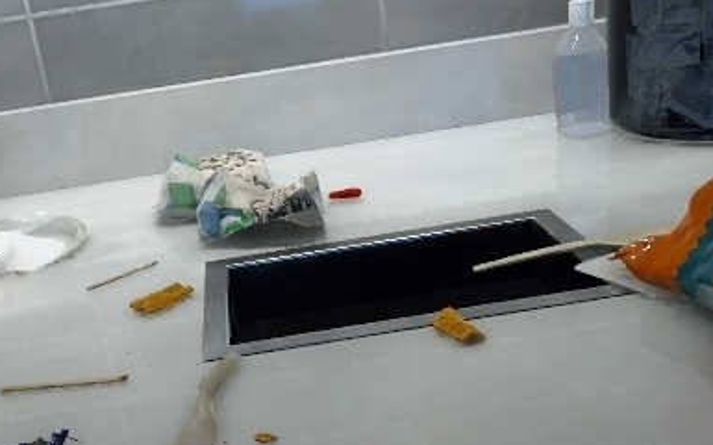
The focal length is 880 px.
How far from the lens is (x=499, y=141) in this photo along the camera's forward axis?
99.7 cm

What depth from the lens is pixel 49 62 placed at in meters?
1.009

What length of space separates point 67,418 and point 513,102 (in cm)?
73.8

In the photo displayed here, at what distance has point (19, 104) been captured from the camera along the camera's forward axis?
101.7 centimetres

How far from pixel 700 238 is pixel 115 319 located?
1.289 feet

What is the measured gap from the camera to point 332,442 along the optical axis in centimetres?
44.4

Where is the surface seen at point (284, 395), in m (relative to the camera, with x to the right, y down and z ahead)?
(-0.041, 0.099, 0.496)

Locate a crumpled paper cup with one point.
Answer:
[234, 208]

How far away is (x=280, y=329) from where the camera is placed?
105.4 cm

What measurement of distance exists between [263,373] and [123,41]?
613 mm

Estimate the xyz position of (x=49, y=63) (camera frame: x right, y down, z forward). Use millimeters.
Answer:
(-356, -182, 1009)

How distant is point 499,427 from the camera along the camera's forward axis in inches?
17.44

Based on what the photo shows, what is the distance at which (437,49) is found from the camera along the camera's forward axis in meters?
1.058

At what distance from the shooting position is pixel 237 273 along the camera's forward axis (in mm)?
712
